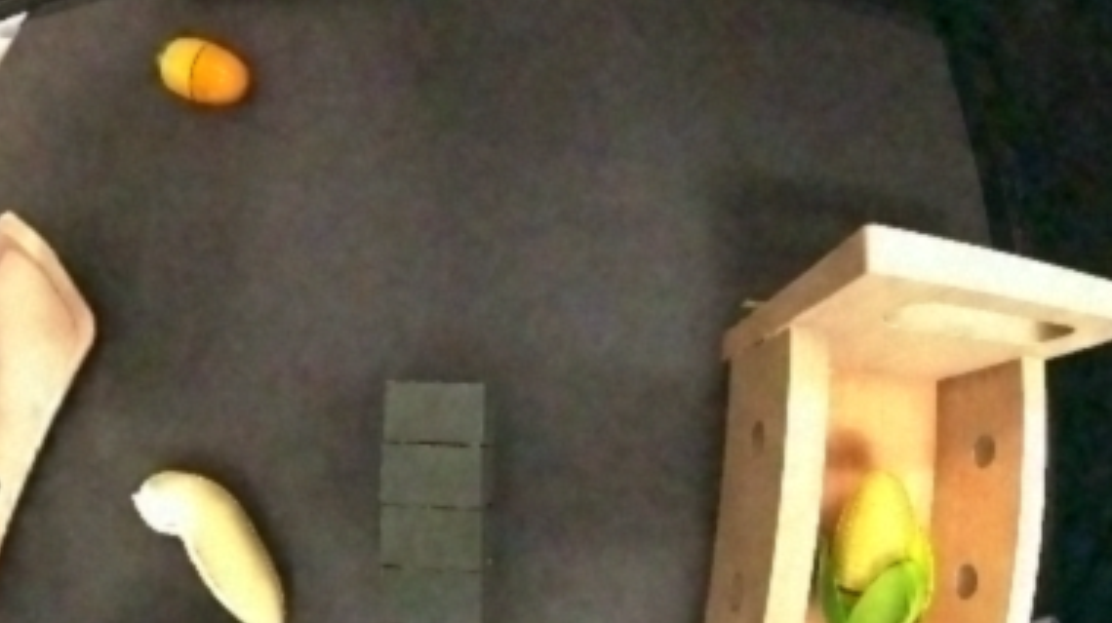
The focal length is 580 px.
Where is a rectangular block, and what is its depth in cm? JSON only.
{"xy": [463, 481], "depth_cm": 19.3}
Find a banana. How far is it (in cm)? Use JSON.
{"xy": [241, 565], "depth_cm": 19.1}
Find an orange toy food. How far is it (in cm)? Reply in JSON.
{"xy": [218, 71], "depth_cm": 24.9}
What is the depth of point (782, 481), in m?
0.159
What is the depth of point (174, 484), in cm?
20.1
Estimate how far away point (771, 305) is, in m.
0.184
